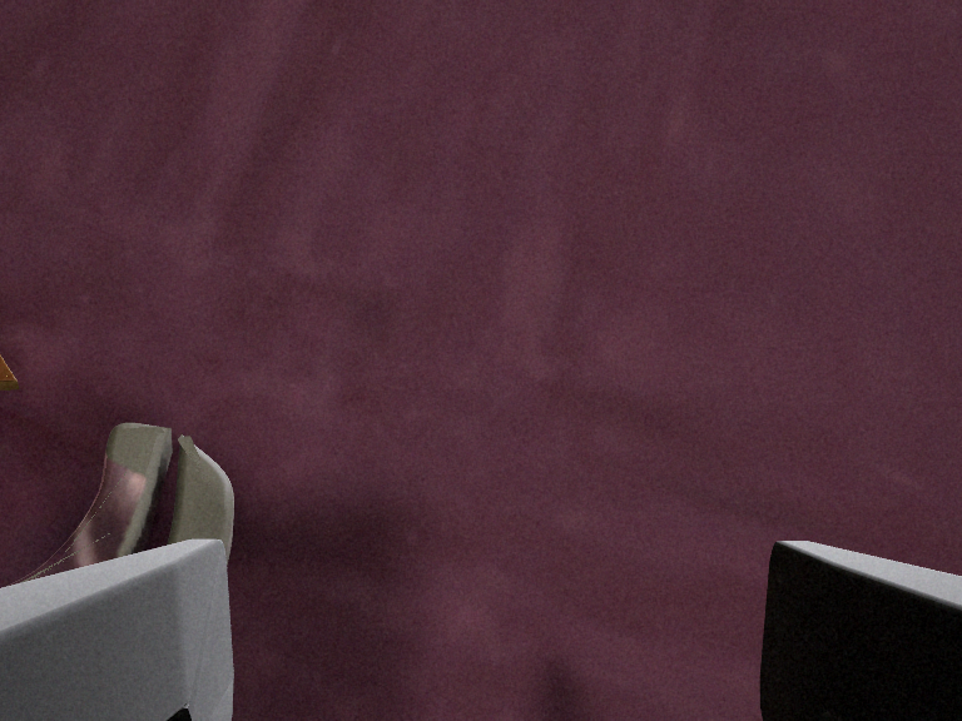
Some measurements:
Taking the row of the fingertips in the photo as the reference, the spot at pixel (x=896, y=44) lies above it.
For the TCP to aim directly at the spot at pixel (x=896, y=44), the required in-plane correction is 0.09 m right and 0.02 m up.
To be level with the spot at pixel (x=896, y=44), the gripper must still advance 0.20 m.
